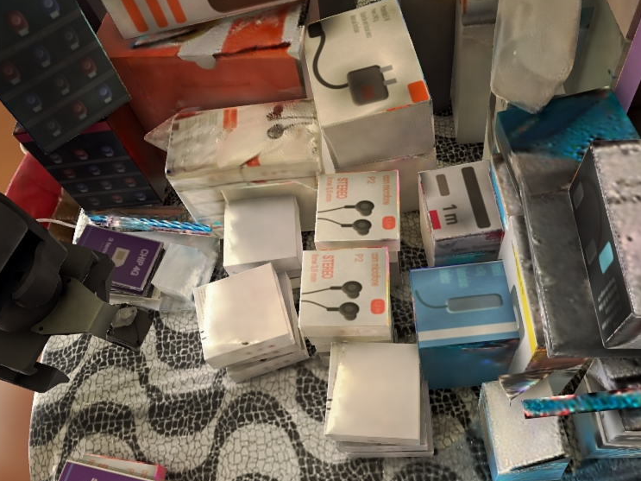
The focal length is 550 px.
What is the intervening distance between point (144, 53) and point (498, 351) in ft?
1.375

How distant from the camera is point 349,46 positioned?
1.671 feet

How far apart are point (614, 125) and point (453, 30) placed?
22.2 centimetres

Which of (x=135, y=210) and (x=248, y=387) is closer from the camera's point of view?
(x=248, y=387)

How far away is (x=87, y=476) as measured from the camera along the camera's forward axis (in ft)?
1.617

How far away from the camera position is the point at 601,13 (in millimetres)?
486

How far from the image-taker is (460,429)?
485 mm

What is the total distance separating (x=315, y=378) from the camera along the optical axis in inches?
20.86

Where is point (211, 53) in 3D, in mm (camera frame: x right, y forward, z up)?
(-102, 516, 174)

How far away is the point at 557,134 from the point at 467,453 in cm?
27.5

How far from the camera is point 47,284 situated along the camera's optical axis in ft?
1.272

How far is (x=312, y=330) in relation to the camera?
0.455 m

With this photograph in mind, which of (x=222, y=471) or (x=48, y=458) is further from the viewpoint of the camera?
(x=48, y=458)

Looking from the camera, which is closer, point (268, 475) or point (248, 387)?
point (268, 475)

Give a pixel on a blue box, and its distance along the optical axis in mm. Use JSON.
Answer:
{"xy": [468, 351], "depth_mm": 441}

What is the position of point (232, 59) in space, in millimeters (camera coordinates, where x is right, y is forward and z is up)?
(-82, 517, 170)

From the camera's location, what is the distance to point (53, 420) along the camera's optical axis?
54.5cm

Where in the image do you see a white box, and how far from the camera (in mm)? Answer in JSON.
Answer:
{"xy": [374, 446], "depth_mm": 443}

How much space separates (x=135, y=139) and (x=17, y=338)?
0.851ft
